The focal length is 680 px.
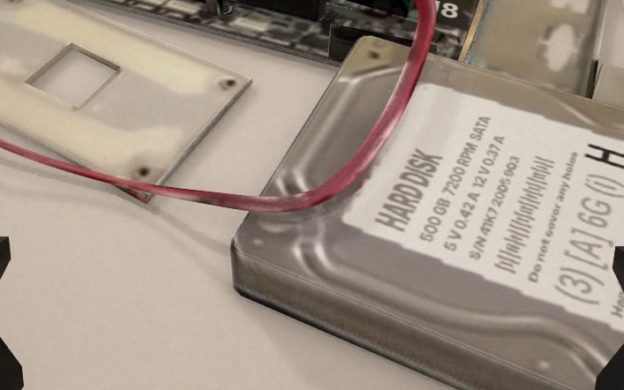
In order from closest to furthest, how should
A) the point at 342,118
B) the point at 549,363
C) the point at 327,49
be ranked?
the point at 549,363
the point at 342,118
the point at 327,49

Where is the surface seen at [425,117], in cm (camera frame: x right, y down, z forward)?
(3.4, -2.3, 20.5)

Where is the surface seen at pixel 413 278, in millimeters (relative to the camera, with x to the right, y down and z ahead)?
(25, 21, 167)

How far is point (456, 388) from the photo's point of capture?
0.555 ft

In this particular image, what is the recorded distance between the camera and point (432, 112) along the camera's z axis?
0.21m

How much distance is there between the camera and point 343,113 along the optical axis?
8.05 inches

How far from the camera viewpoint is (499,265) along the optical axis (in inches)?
6.74

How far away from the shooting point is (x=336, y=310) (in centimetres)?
16.7

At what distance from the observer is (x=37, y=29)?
251 mm

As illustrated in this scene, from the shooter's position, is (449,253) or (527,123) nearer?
(449,253)

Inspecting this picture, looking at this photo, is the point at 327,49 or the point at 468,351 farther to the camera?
the point at 327,49

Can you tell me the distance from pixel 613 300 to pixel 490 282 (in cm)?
3.0

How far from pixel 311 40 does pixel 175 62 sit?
50mm

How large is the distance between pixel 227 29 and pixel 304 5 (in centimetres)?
3.0

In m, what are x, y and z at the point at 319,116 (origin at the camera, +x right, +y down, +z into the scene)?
(0.002, -0.023, 0.203)

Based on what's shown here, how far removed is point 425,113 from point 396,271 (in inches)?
2.32

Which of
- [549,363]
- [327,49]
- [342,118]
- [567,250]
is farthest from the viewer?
[327,49]

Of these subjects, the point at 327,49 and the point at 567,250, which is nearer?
the point at 567,250

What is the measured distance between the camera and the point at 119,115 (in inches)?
8.81

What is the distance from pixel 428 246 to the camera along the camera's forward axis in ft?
0.57

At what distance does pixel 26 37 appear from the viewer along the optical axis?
24.8cm

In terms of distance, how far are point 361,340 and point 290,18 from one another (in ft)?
0.45
